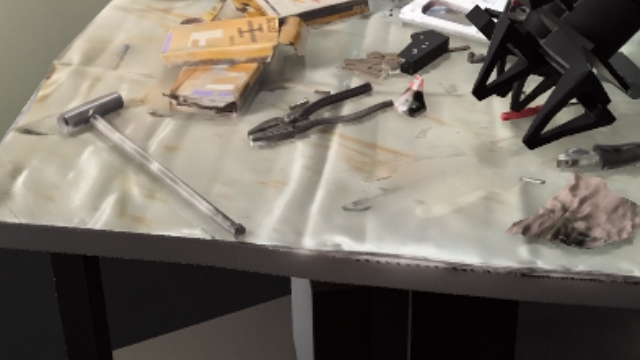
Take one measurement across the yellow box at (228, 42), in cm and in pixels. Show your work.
Physical span ≈ 21.3 cm
Endpoints: (161, 49), (307, 34)
Apparent span = √((307 - 161)² + (49 - 34)²) = 147 px
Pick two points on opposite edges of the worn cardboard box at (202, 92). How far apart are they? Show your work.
Physical span ≈ 12.5 cm
Endpoints: (164, 96), (253, 89)
Apparent span = √((253 - 164)² + (96 - 89)²) = 89 px
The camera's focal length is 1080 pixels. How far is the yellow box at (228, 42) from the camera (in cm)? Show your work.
Distance = focal length × physical span / apparent span = 1080 × 21.3 / 147 = 156.5 cm
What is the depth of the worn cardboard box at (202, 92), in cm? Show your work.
Distance = focal length × physical span / apparent span = 1080 × 12.5 / 89 = 151.7 cm
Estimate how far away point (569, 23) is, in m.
0.966
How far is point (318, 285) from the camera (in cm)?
176.2
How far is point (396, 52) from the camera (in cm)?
159.8
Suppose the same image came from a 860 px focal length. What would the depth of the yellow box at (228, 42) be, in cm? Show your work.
Distance = focal length × physical span / apparent span = 860 × 21.3 / 147 = 124.6 cm
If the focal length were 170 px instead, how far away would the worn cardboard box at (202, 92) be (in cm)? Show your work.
Distance = focal length × physical span / apparent span = 170 × 12.5 / 89 = 23.9 cm
